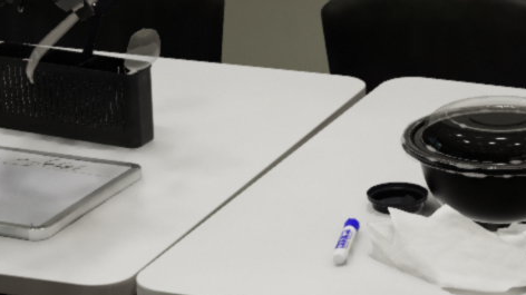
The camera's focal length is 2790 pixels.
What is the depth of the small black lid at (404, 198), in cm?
370.4
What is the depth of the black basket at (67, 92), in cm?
399.5
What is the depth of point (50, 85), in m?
3.995
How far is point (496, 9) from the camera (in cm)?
439.7
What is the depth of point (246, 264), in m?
3.506
